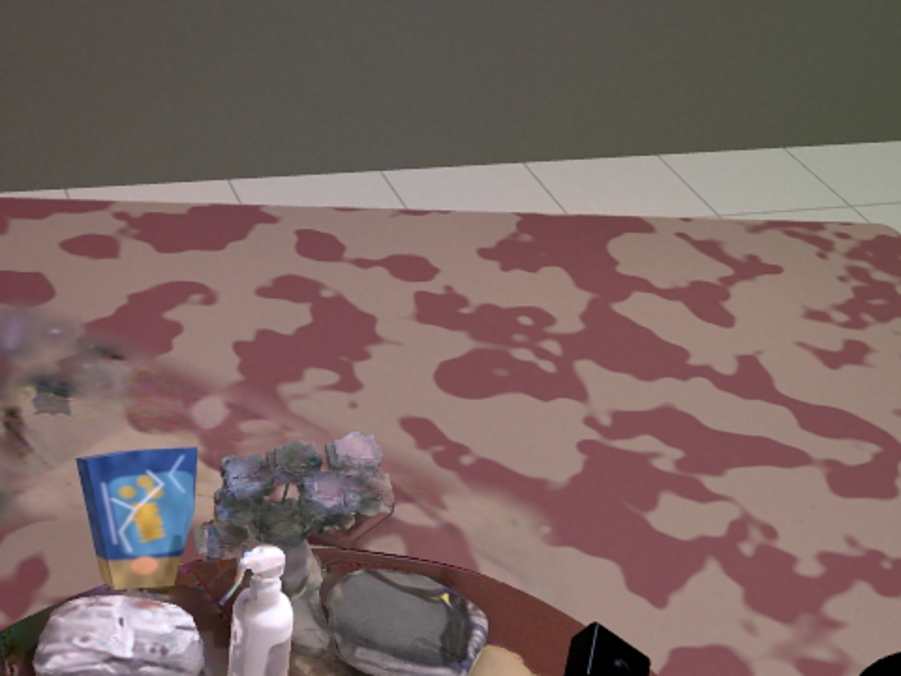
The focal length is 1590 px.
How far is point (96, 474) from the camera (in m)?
1.381
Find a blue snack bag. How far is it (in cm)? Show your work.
Position in the image: (117, 491)
Opposite edges: (135, 451), (144, 587)
Size in the image = sqrt((144 - 135)**2 + (587 - 451)**2) = 136 px
True size ~ 11.8 cm
Depth = focal length * true size / size in the image = 1590 * 11.8 / 136 = 138.0 cm
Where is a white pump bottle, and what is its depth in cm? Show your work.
Position in the image: (269, 637)
Opposite edges: (233, 608), (292, 613)
Size in the image = sqrt((292 - 233)**2 + (613 - 608)**2) = 59 px
True size ~ 4.7 cm
Depth = focal length * true size / size in the image = 1590 * 4.7 / 59 = 126.7 cm
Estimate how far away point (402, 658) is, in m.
1.354
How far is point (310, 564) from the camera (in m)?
1.397
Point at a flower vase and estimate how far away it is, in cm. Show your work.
Position in the image: (231, 504)
Opposite edges: (195, 543), (393, 496)
Size in the image = sqrt((393 - 195)**2 + (543 - 496)**2) = 204 px
True size ~ 17.8 cm
Depth = focal length * true size / size in the image = 1590 * 17.8 / 204 = 138.7 cm
